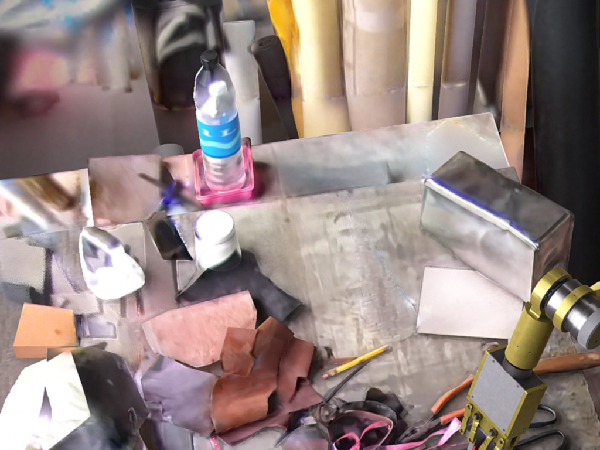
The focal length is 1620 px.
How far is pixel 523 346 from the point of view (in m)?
2.203

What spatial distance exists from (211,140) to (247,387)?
505mm

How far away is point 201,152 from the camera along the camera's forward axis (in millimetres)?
3071

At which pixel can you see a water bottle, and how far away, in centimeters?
(214, 145), 292.8 centimeters

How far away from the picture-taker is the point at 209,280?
111.45 inches

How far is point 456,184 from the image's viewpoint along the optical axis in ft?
9.003

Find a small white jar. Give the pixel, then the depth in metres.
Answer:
[214, 252], 2.814 metres

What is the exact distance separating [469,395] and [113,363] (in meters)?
0.669

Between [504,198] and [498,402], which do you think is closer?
[498,402]

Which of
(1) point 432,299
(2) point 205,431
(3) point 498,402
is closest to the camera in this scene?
(3) point 498,402

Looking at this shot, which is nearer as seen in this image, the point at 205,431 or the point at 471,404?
the point at 471,404

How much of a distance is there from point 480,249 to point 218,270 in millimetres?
461

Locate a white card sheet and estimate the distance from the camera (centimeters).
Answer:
(469, 307), 275.0 centimeters

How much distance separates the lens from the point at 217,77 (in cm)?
284.3

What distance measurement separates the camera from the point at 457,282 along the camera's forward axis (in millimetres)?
2797

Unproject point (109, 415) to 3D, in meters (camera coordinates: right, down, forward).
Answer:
(-0.301, 0.300, 2.549)

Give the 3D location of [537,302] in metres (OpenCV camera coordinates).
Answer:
(0.316, 0.103, 2.153)

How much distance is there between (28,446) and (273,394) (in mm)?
412

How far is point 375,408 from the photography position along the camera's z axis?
8.518 ft

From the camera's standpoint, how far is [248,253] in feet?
9.453

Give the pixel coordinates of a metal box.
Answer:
(478, 209)
